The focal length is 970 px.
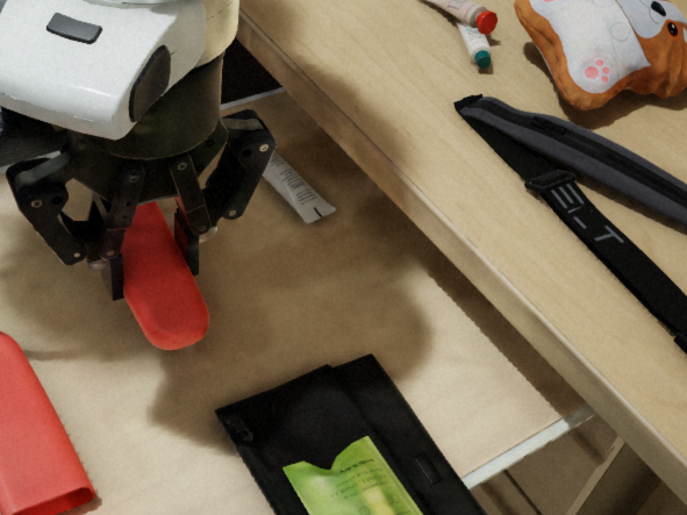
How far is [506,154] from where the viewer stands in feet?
2.057

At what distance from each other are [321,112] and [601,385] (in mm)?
261

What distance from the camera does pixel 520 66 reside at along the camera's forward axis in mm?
699

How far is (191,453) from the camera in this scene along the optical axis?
1.756 ft

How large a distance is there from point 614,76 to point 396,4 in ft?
0.583

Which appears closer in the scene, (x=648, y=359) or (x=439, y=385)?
(x=648, y=359)

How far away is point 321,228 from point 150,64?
28.8 centimetres

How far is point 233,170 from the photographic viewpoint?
54.5 centimetres

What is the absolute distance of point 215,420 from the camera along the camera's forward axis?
1.809 ft

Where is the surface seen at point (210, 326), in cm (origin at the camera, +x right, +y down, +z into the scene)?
(-8.0, 4.1, 59.4)

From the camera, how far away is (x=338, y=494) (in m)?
0.507

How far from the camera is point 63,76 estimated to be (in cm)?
37.6

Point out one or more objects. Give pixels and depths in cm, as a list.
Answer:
- black belt bag [527, 135]: 62.8 cm
- red case [45, 483]: 49.0 cm
- orange white plush [607, 36]: 64.8 cm

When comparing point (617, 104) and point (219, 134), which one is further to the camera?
point (617, 104)

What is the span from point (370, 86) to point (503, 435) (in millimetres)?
248

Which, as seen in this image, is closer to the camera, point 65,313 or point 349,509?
point 349,509

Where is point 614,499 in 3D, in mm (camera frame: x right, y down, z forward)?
(217, 194, 781)

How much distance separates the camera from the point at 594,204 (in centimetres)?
61.2
